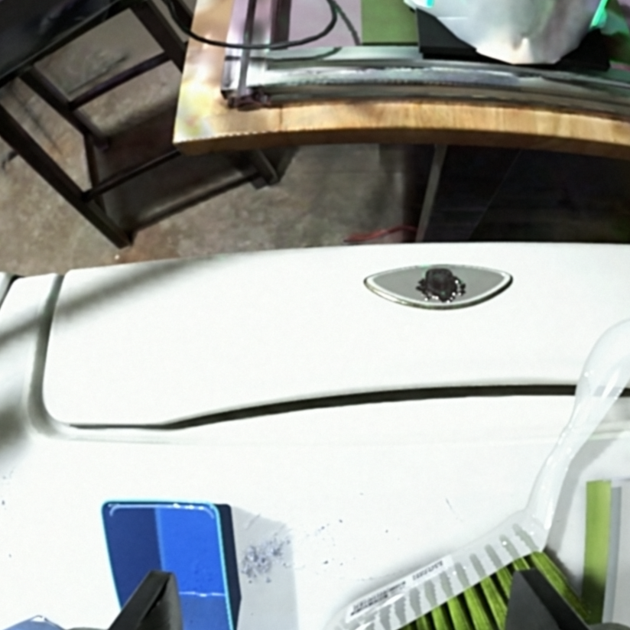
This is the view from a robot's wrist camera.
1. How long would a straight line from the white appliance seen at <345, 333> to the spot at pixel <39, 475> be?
approx. 21.0 centimeters
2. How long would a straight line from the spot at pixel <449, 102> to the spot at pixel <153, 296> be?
approx. 29.3 centimeters
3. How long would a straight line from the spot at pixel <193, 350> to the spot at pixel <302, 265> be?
approx. 9.1 centimeters
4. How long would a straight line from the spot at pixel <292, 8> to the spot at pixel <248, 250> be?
approx. 80.6 centimeters
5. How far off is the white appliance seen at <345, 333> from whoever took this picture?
approx. 28.1 centimeters
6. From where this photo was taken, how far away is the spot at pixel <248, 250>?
approx. 120.1 centimeters
